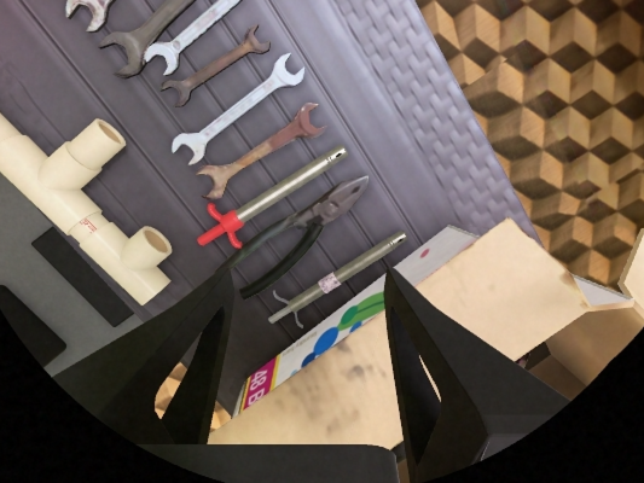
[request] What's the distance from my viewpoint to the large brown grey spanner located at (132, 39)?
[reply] 31.8cm
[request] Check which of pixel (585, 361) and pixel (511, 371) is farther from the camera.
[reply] pixel (585, 361)
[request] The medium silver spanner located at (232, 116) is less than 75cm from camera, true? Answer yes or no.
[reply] yes
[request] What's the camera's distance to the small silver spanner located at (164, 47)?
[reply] 32.1cm
